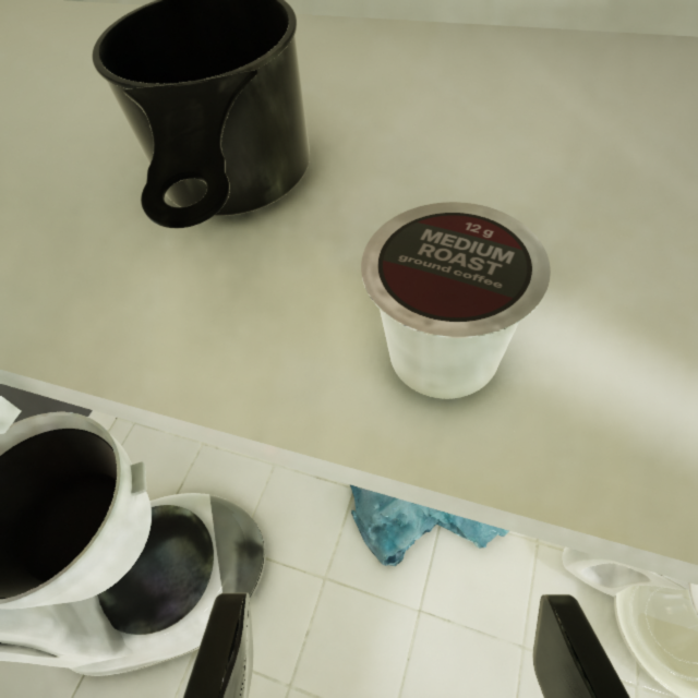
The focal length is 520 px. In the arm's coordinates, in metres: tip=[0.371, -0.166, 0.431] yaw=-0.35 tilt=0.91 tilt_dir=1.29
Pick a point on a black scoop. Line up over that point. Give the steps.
Black scoop: at (224, 70)
Going straight down, the gripper lands at: (401, 680)
Error right in the picture ≈ -0.067 m
Error up in the picture ≈ 0.225 m
Picture right, in the arm's axes = (cos(yaw), sin(yaw)) = (cos(-0.35), sin(-0.35)) = (0.939, -0.343)
Picture up, in the arm's axes = (-sin(yaw), cos(yaw)) = (0.343, 0.939)
Move = error right × picture right + error up × picture up = -0.067 × (0.939, -0.343) + 0.225 × (0.343, 0.939) = (0.014, 0.234) m
Target = tip + move = (0.371, -0.166) + (0.014, 0.234) = (0.385, 0.068) m
Distance to move = √(0.014² + 0.234²) = 0.234 m
Lined up before moving (within 0.02 m)? 0.234 ≥ 0.02, so no
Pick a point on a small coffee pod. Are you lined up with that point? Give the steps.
Small coffee pod: at (450, 327)
Going straight down, the gripper lands at: (401, 680)
Error right in the picture ≈ 0.018 m
Error up in the picture ≈ 0.058 m
Picture right, in the arm's axes = (cos(yaw), sin(yaw)) = (cos(-0.35), sin(-0.35)) = (0.939, -0.343)
Picture up, in the arm's axes = (-sin(yaw), cos(yaw)) = (0.343, 0.939)
Move = error right × picture right + error up × picture up = 0.018 × (0.939, -0.343) + 0.058 × (0.343, 0.939) = (0.037, 0.048) m
Target = tip + move = (0.371, -0.166) + (0.037, 0.048) = (0.408, -0.118) m
Distance to move = √(0.037² + 0.048²) = 0.061 m
Lined up (within 0.02 m)? 0.061 ≥ 0.02, so no
